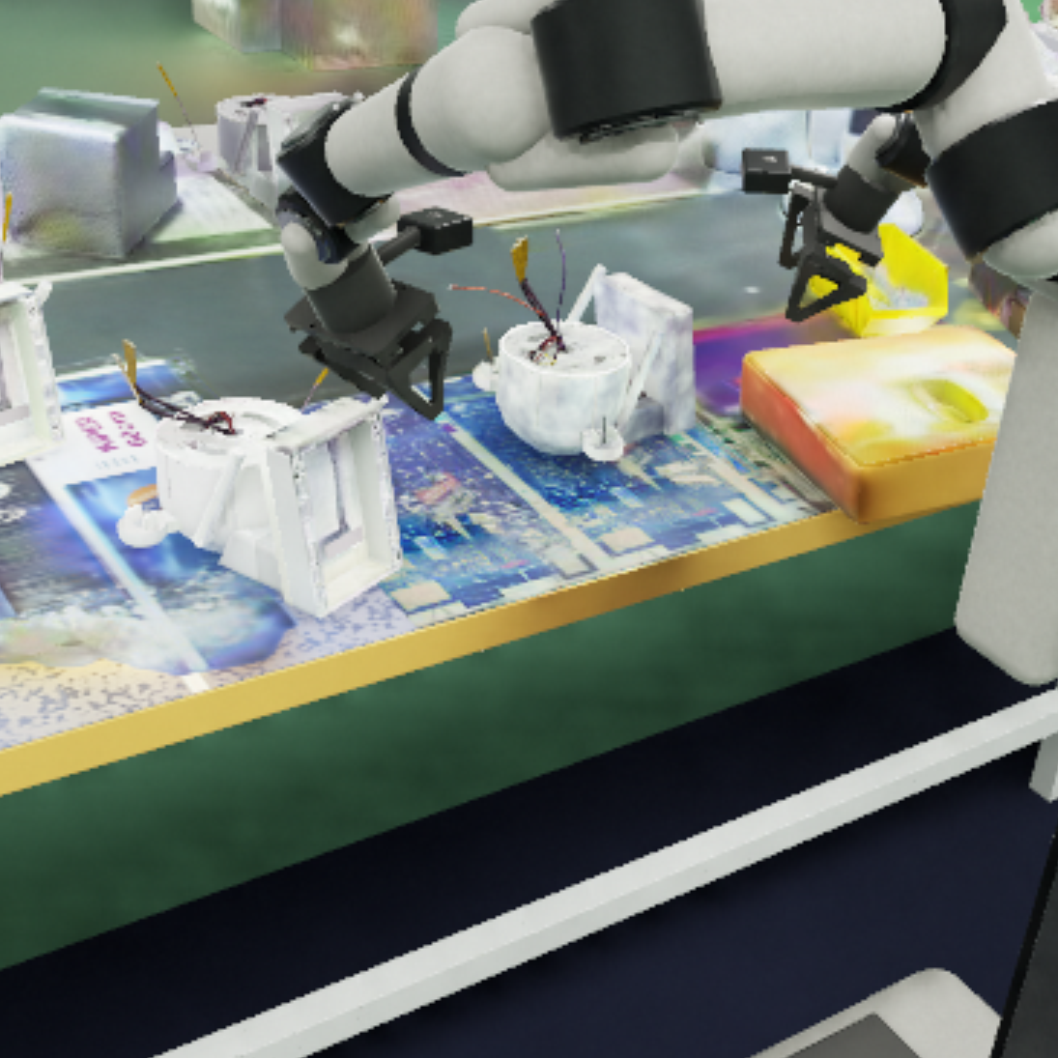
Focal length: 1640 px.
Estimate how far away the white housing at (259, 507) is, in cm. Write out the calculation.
Actual size: about 20.5 cm
Opposite edges: (124, 510), (393, 505)
Apparent size = sqrt((393 - 124)^2 + (510 - 505)^2) = 269 px
Depth = focal length * actual size / apparent size = 1640 * 20.5 / 269 = 125.0 cm
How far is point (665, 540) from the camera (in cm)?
142.6
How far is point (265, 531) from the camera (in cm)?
128.7
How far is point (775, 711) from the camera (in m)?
2.466
